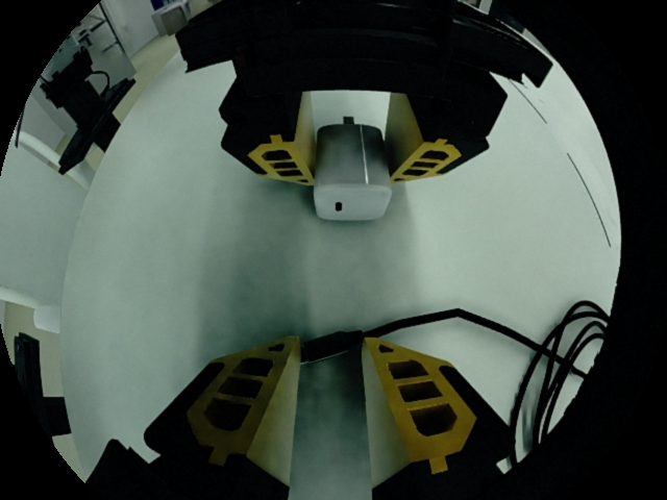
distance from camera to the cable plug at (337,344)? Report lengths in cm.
Around 10.0 cm.
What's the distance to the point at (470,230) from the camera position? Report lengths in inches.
4.9 in, roughly.
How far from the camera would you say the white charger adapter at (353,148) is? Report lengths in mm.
Roughly 104 mm.
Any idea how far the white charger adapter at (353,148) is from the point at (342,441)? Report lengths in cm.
Roughly 14.3 cm.
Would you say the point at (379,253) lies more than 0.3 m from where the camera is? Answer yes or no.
no
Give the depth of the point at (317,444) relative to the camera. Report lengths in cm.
Roughly 8.8 cm from the viewpoint.
